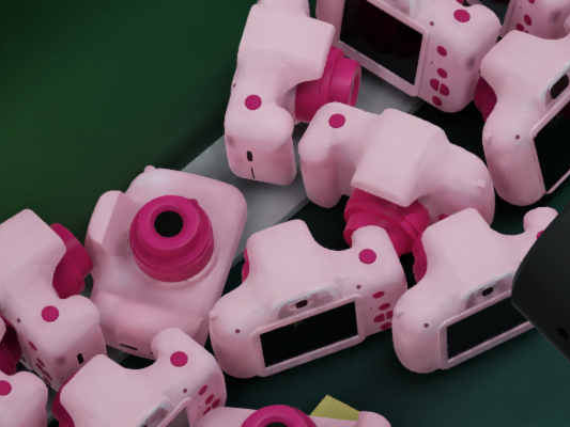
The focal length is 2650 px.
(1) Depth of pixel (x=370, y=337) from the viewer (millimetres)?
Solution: About 1131 millimeters.
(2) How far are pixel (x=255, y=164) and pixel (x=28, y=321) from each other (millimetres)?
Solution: About 129 millimeters.
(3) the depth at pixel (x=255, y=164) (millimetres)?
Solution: About 1149 millimeters.
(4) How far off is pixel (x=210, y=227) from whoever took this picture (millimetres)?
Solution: About 1119 millimeters.
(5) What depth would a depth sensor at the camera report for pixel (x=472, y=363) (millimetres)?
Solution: About 1122 millimeters.
